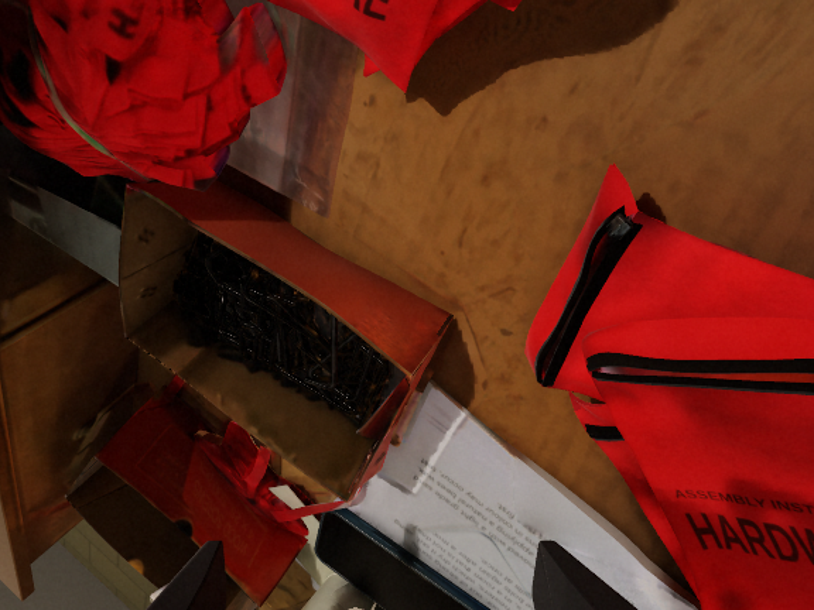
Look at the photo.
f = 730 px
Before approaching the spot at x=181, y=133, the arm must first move 9 cm left and 3 cm up.
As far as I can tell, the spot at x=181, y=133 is 36 cm from the camera.
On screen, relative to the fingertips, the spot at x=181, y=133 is higher.
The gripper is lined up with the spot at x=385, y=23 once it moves 1 cm right and 9 cm up.
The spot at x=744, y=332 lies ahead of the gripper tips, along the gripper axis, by 12 cm.
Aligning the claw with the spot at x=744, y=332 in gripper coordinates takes 14 cm right and 1 cm down.
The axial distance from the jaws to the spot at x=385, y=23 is 19 cm.
